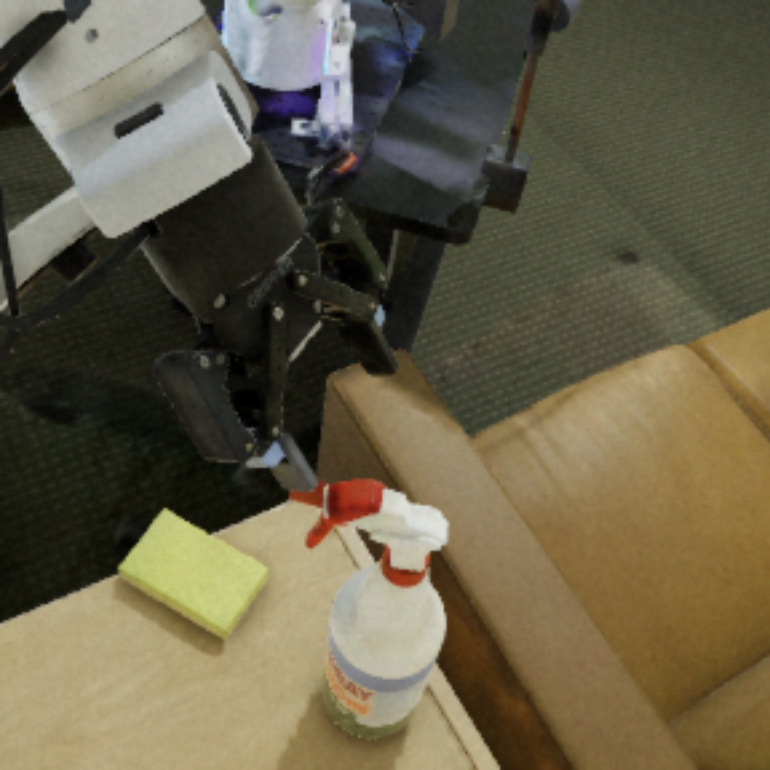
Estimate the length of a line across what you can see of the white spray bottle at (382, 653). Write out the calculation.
Physical span ≈ 7.7 cm
Edge pixels: (329, 638), (432, 667)
Span in the image = √((432 − 329)² + (667 − 638)²) = 107 px
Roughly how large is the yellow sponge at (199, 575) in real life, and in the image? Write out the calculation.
Physical span ≈ 11.8 cm
Edge pixels: (139, 540), (248, 605)
Span in the image = √((248 − 139)² + (605 − 540)²) = 127 px
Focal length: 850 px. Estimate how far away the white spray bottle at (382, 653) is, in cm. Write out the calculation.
Distance from the camera = focal length × physical span / span in the image = 850 × 7.7 / 107 = 61.2 cm
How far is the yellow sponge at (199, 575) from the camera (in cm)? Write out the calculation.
Distance from the camera = focal length × physical span / span in the image = 850 × 11.8 / 127 = 79.0 cm
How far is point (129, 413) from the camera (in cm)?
174.1
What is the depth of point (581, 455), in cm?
123.5
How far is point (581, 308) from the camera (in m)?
2.08
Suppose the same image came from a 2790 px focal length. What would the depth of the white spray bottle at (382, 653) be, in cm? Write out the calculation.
Distance from the camera = focal length × physical span / span in the image = 2790 × 7.7 / 107 = 200.8 cm
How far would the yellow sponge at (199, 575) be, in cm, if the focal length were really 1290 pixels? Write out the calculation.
Distance from the camera = focal length × physical span / span in the image = 1290 × 11.8 / 127 = 119.9 cm
